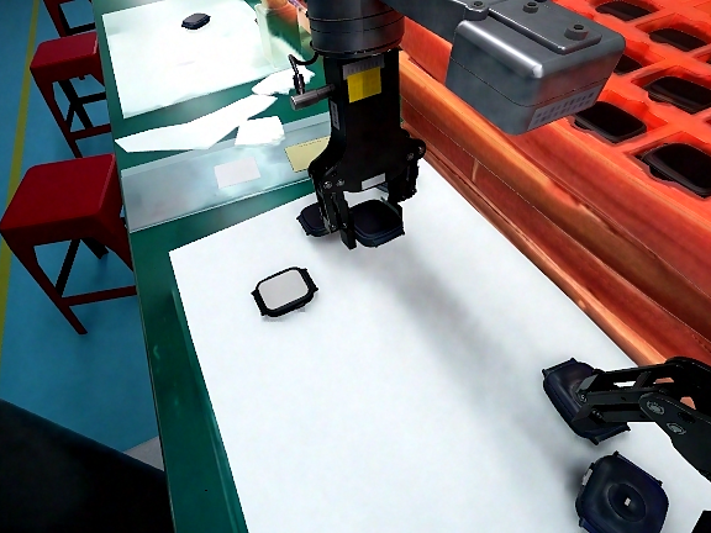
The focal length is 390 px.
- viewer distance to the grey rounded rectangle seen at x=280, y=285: 36 cm.
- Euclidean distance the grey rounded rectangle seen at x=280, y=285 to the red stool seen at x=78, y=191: 88 cm.
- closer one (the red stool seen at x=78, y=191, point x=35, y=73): The red stool seen at x=78, y=191.
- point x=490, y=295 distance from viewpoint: 36 cm.
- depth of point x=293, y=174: 48 cm.
